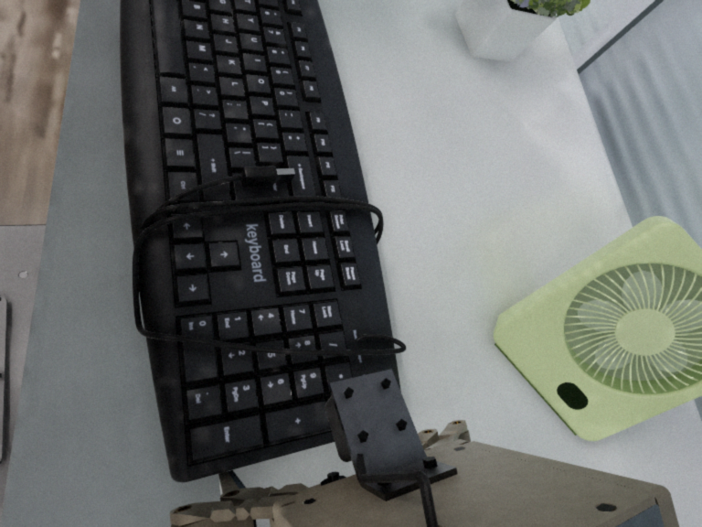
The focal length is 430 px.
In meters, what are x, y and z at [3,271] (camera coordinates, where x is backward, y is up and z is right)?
(-0.684, -0.012, -0.554)

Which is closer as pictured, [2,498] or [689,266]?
[689,266]

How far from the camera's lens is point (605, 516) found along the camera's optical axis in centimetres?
9.8

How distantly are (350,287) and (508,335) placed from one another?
175 millimetres

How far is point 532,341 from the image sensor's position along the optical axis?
1.218 ft

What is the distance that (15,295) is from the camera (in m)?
0.679

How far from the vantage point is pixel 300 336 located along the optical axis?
256mm

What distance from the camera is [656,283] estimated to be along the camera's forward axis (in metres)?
0.334

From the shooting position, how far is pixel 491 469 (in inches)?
5.42

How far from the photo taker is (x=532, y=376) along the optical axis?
1.249ft

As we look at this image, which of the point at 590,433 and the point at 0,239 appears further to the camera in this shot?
the point at 0,239

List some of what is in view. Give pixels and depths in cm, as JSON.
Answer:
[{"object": "light green desk fan", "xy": [644, 318], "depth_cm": 33.5}]

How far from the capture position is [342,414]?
15.4cm

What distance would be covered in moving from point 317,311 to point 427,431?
94 mm

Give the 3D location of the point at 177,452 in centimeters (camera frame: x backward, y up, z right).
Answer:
(-21.5, -9.5, -8.7)

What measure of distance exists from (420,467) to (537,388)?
28.0cm

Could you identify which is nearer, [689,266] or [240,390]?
[240,390]

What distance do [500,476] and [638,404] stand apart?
300mm
